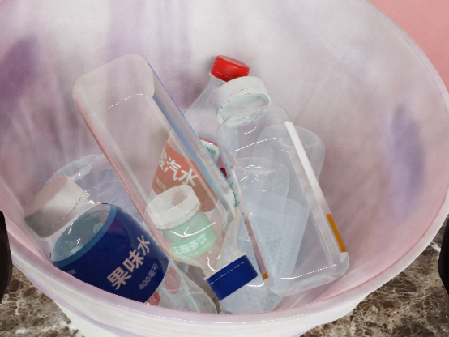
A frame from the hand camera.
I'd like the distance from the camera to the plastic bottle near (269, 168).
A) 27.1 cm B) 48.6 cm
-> A
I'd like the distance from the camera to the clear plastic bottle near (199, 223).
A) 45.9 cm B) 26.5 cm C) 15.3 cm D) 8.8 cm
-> B
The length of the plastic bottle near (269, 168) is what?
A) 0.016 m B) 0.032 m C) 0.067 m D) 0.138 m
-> D
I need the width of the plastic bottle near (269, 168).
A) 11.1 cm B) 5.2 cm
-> B
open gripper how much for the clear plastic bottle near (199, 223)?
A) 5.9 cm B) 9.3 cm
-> A
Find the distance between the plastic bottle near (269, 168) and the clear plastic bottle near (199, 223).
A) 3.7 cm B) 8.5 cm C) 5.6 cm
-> C
